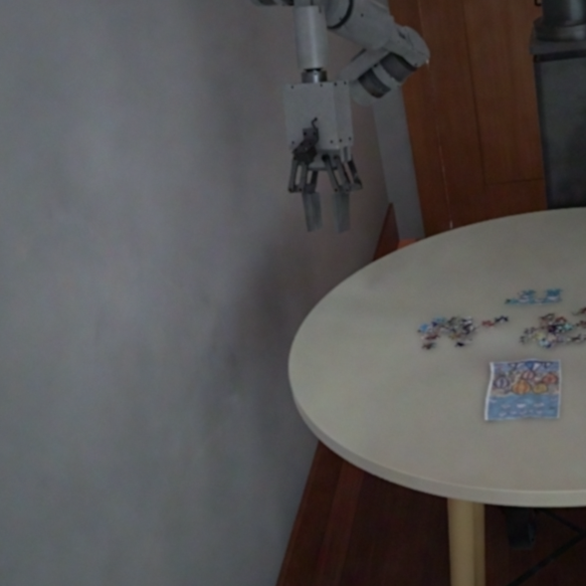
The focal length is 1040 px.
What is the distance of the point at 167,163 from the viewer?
5.523 feet

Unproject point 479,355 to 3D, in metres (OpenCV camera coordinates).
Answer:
(0.257, 0.087, 1.429)

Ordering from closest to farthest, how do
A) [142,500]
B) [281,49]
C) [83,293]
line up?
1. [83,293]
2. [142,500]
3. [281,49]

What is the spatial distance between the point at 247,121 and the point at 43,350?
991mm

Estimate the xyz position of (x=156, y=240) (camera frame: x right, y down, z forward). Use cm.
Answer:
(-20.7, -8.0, 161.0)

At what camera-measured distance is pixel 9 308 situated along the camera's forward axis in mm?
1183

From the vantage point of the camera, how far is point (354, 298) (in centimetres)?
166.5

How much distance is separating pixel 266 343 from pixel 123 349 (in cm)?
67.2

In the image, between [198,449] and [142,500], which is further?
[198,449]

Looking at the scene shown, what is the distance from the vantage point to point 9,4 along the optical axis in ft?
4.101

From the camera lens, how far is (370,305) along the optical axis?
5.354 feet

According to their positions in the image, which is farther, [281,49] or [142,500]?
[281,49]

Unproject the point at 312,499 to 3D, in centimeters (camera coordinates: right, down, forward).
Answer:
(4.4, 45.4, 228.2)

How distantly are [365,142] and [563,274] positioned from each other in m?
1.832

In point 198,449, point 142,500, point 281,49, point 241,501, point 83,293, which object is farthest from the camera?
point 281,49

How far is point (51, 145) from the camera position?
1314 millimetres

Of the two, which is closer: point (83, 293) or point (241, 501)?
point (83, 293)

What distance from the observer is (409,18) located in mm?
3356

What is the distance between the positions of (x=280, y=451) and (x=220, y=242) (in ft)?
1.598

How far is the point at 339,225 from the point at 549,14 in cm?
59.4

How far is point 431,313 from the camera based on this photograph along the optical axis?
1.567m

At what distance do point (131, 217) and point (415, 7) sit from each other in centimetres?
207.4

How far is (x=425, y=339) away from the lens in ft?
4.904
